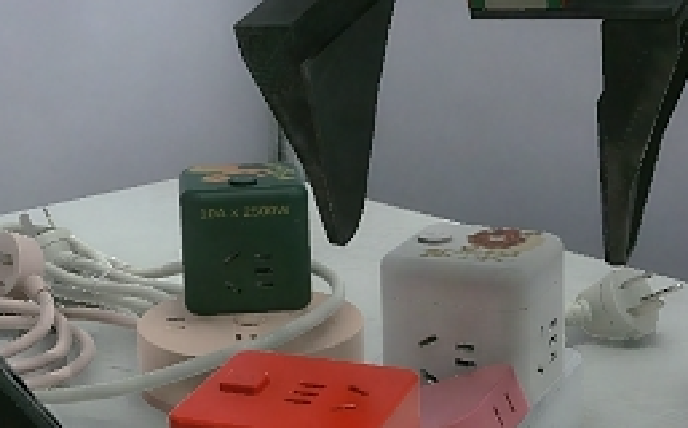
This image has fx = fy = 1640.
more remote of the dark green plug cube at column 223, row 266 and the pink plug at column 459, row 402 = The dark green plug cube.
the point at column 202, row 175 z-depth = 75.2 cm.
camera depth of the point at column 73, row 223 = 101.2 cm.
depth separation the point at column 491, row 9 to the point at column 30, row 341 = 27.8 cm.
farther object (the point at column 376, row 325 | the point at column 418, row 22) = The point at column 418, row 22.
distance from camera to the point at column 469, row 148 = 109.2 cm.
